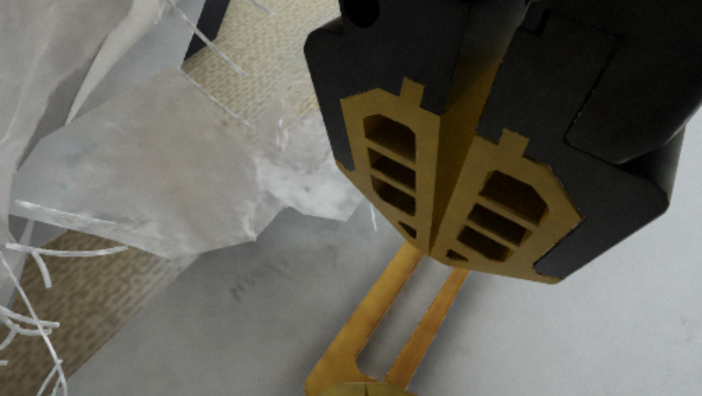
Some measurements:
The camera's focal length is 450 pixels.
Going by depth from the camera, is point (406, 208) the nearer one relative to point (188, 110)?
A. No
B. Yes
B
So how far is point (211, 124) from point (64, 198)?
A. 158 millimetres
B. 46 millimetres
C. 85 millimetres
B
Point (64, 198) is how far from the camera?
A. 152 millimetres
B. 104 millimetres
C. 222 millimetres
B
For this image, determine the depth of point (517, 285).
A. 335 millimetres
B. 730 millimetres
C. 70 millimetres
D. 154 millimetres
D
How much is the distance from point (300, 155) to point (406, 208)?
A. 22 millimetres
B. 62 millimetres
C. 106 millimetres
D. 37 millimetres
B
